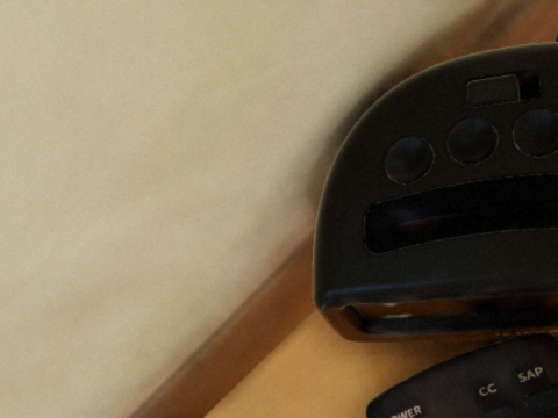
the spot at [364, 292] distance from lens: 17.5 cm
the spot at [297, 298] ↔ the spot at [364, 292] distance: 11.7 cm
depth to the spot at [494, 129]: 17.3 cm
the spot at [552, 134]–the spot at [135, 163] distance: 9.1 cm
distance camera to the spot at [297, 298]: 29.1 cm
